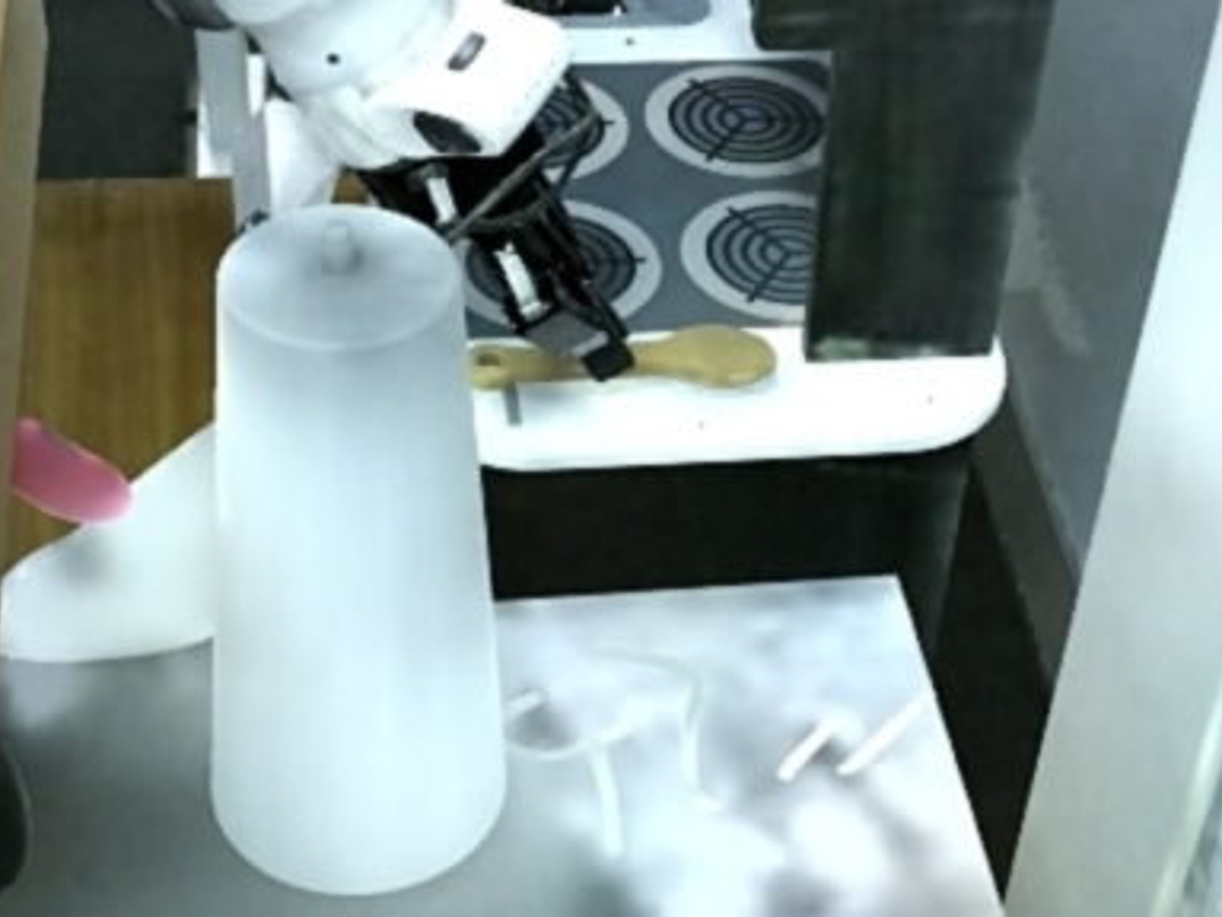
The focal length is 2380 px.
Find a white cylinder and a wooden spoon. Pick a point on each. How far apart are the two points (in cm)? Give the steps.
White cylinder: at (335, 781), depth ≈ 65.6 cm
Wooden spoon: at (679, 351), depth ≈ 118.3 cm
Gap in the image plane ≈ 16.5 cm
Depth gap = 118.3 - 65.6 = 52.7 cm
Total distance = √(gap in the image plane² + depth gap²) = √(16.5² + 52.7²) = 55.2 cm
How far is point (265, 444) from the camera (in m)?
0.592
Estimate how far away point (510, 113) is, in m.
0.987
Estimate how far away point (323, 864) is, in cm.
67.6
